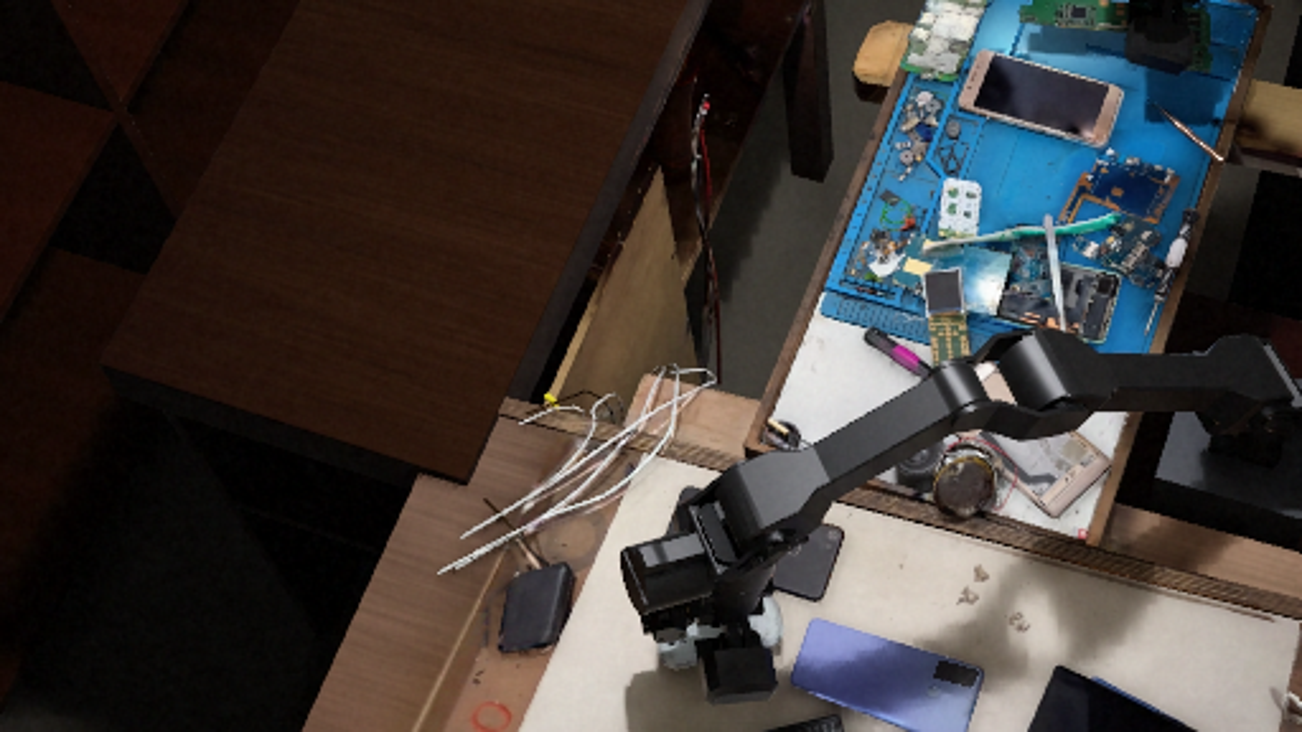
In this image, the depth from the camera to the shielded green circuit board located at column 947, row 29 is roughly 2.2 meters.
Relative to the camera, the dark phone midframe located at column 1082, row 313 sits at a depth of 2.1 meters.
